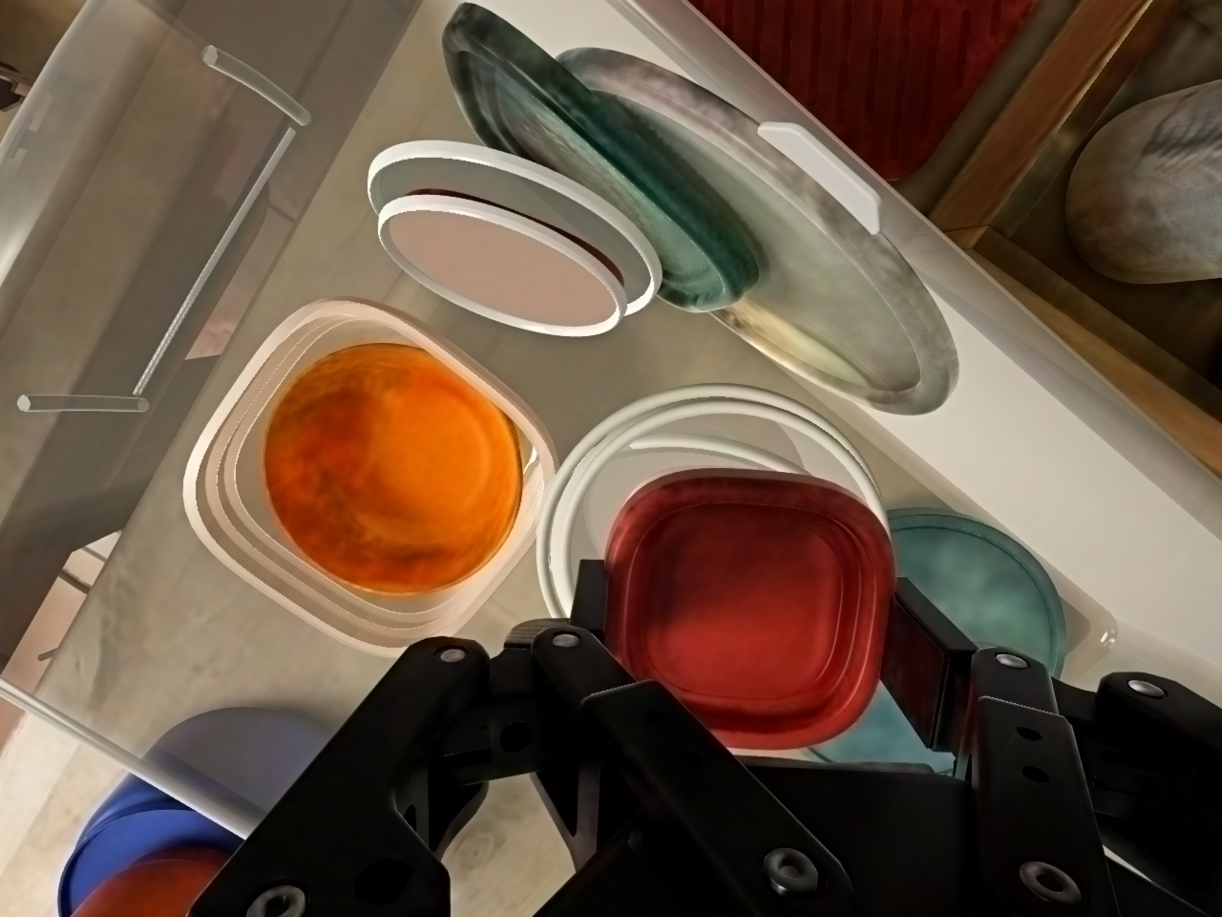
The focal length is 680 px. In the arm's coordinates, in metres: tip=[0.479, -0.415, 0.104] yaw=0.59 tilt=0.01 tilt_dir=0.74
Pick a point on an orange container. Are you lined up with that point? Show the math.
Orange container: at (335, 455)
Spot straight below the gripper: (728, 577)
Error right in the image ≈ -0.125 m
Error up in the image ≈ 0.014 m
Image right, in the arm's axes = (cos(yaw), sin(yaw)) = (cos(0.59), sin(0.59)) = (0.831, 0.556)
Image up, in the arm's axes = (-sin(yaw), cos(yaw)) = (-0.556, 0.831)
Move = error right × image right + error up × image up = -0.125 × (0.831, 0.556) + 0.014 × (-0.556, 0.831) = (-0.112, -0.058) m
New position = tip + move = (0.479, -0.415) + (-0.112, -0.058) = (0.367, -0.473) m
Length of the move = √((-0.112)² + (-0.058)²) = 0.126 m
Lined up (within 0.02 m)? 0.126 ≥ 0.02, so no
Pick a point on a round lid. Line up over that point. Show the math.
Round lid: at (572, 293)
Spot straight below the gripper: (728, 577)
Error right in the image ≈ -0.046 m
Error up in the image ≈ 0.070 m
Image right, in the arm's axes = (cos(yaw), sin(yaw)) = (cos(0.59), sin(0.59)) = (0.831, 0.556)
Image up, in the arm's axes = (-sin(yaw), cos(yaw)) = (-0.556, 0.831)
Move = error right × image right + error up × image up = -0.046 × (0.831, 0.556) + 0.070 × (-0.556, 0.831) = (-0.077, 0.033) m
New position = tip + move = (0.479, -0.415) + (-0.077, 0.033) = (0.402, -0.382) m
Length of the move = √((-0.077)² + 0.033²) = 0.084 m
Lined up before moving (within 0.02 m)? 0.084 ≥ 0.02, so no
